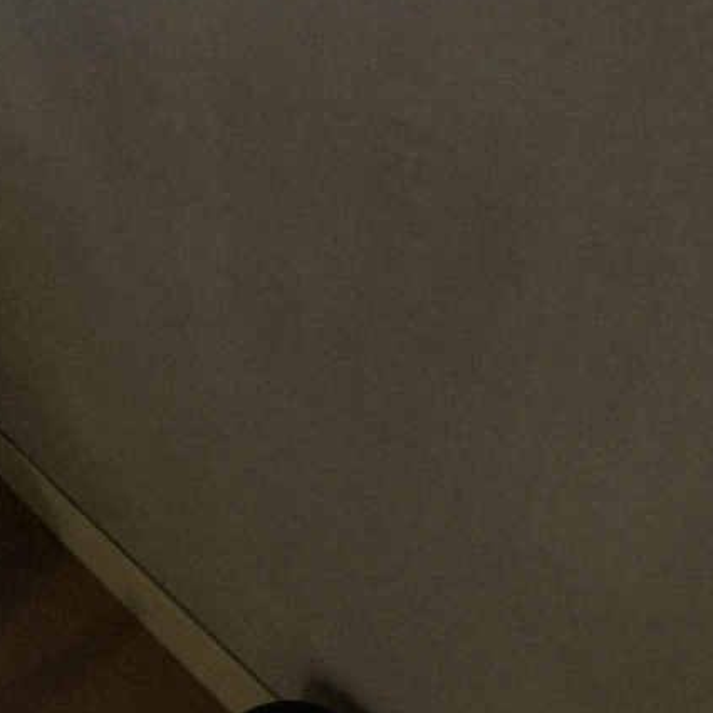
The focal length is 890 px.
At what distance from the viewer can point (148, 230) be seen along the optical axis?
200 millimetres

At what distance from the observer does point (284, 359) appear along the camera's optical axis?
185 millimetres

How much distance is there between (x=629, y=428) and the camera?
12.7cm

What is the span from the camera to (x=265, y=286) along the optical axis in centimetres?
17.8

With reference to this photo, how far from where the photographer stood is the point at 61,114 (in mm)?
203

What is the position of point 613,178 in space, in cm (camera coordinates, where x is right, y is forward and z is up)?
(3.3, 11.1, 2.3)

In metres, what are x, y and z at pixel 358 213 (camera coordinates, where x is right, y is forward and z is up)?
(0.001, 0.149, 0.024)

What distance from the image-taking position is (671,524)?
0.129m

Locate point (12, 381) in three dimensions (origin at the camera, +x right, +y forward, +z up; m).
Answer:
(-0.133, 0.328, -0.008)

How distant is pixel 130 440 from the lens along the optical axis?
0.878 feet

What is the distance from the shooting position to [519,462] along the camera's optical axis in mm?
148

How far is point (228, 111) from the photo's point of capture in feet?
0.523
